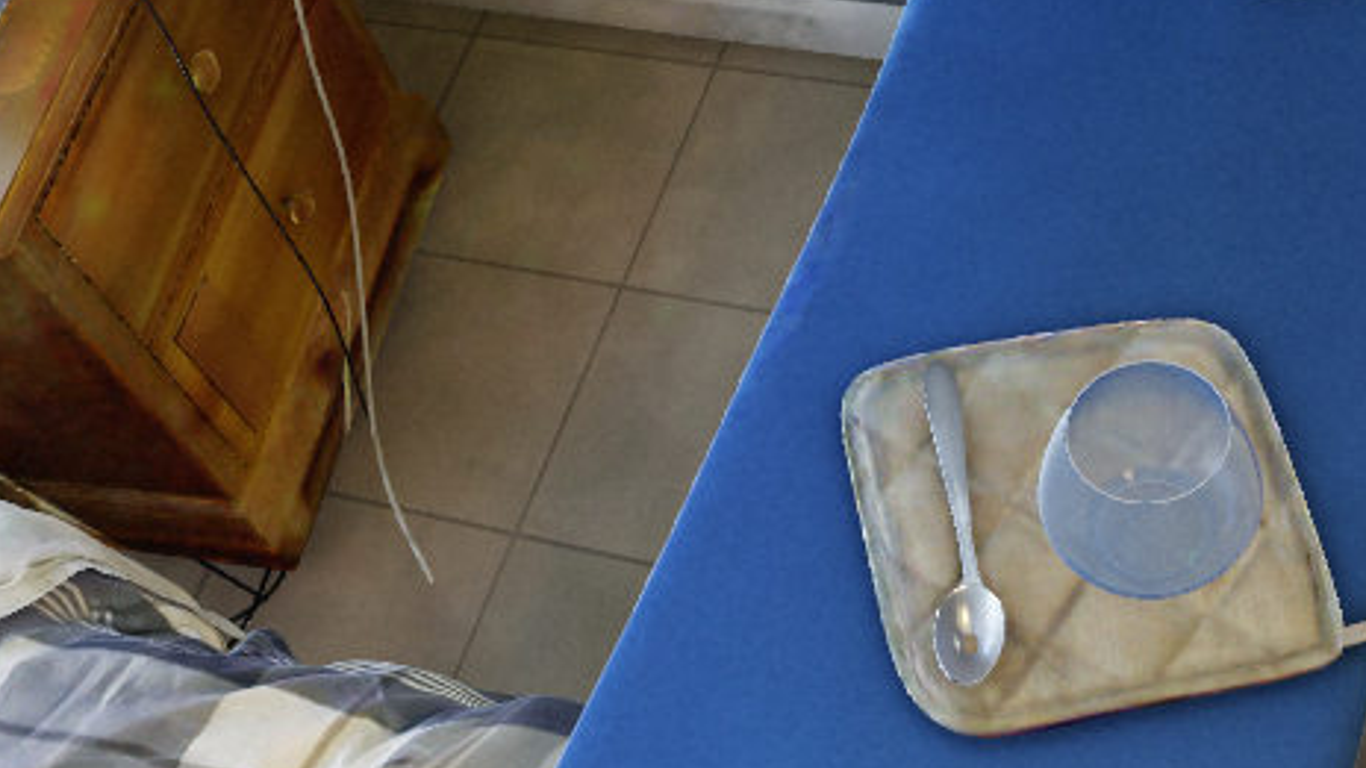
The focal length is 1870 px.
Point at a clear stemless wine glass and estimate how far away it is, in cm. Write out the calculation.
Location: (1170, 486)
Opposite edges: (1068, 564), (1230, 403)
Size in pixels = √((1230 - 1068)² + (564 - 403)²) = 228 px
Real size ≈ 10.2 cm
Depth = focal length × real size / size in pixels = 1870 × 10.2 / 228 = 83.7 cm
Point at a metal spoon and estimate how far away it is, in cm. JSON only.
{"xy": [952, 657], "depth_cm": 88.2}
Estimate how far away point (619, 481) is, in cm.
202.5
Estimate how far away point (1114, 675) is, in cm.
86.8
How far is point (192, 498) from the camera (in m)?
1.977
